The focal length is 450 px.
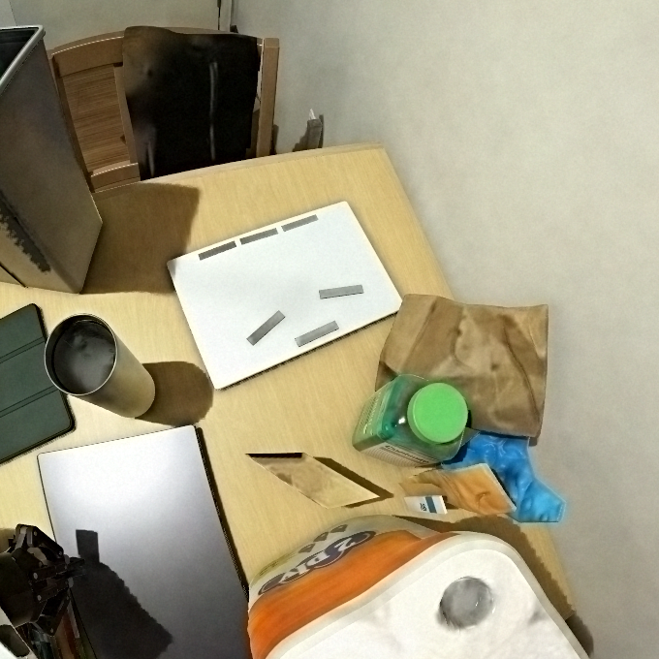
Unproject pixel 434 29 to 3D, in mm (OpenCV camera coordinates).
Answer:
(138, -417, 510)

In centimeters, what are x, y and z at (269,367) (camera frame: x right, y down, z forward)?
(-8.0, 5.1, 59.4)

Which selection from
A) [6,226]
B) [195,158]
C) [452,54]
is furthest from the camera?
[195,158]

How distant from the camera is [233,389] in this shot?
0.584 meters

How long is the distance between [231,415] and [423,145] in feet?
1.590

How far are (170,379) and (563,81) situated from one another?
587 millimetres

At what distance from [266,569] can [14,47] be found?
63.3cm

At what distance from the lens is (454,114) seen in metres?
0.540

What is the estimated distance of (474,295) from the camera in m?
0.627

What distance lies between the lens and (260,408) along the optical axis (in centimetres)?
58.2

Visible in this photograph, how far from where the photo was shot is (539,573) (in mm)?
562

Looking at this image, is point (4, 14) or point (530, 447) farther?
point (4, 14)

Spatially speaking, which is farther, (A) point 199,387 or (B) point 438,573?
(A) point 199,387

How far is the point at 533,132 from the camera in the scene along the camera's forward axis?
418mm

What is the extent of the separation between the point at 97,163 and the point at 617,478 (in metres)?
1.817

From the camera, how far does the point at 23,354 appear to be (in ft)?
1.735

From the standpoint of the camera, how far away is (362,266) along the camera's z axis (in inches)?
25.99
